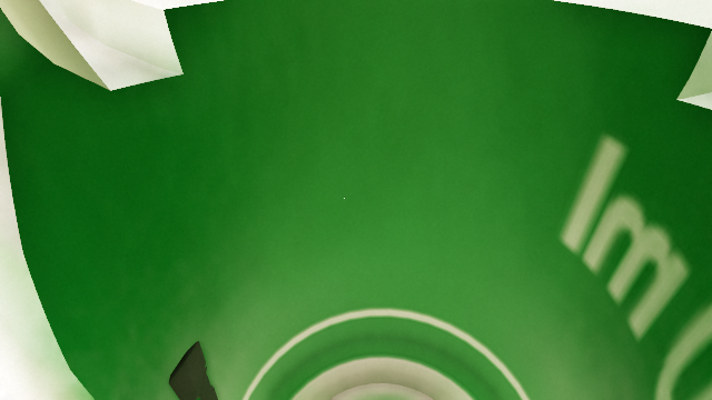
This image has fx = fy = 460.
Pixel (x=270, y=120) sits 7.3cm from the camera.
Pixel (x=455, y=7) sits 6.6cm from the camera.
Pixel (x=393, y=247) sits 10.2cm from the camera.
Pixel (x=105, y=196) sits 5.1cm from the camera.
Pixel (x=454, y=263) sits 10.0cm from the camera.
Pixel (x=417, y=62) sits 7.2cm from the camera.
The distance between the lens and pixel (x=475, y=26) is 6.6cm.
